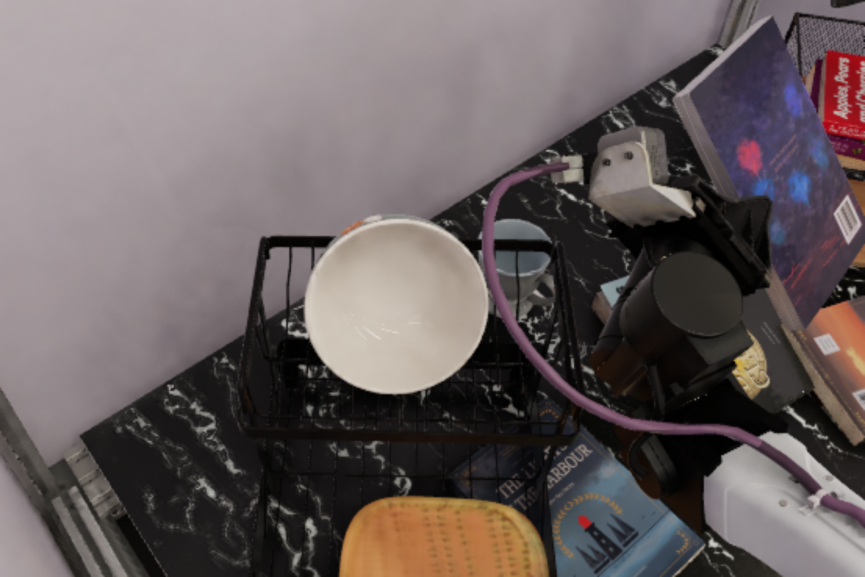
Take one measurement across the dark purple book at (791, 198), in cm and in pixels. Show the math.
True size ≈ 22.1 cm
Endpoints: (720, 54), (835, 285)
Size in the image = √((835 − 720)² + (285 − 54)²) = 258 px
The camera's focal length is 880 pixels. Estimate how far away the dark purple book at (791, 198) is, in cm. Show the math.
Distance = focal length × true size ÷ size in the image = 880 × 22.1 ÷ 258 = 75.4 cm
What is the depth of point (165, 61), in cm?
76.3
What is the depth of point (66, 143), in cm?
74.6
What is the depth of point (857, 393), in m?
0.952
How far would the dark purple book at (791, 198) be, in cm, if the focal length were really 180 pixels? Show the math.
Distance = focal length × true size ÷ size in the image = 180 × 22.1 ÷ 258 = 15.4 cm
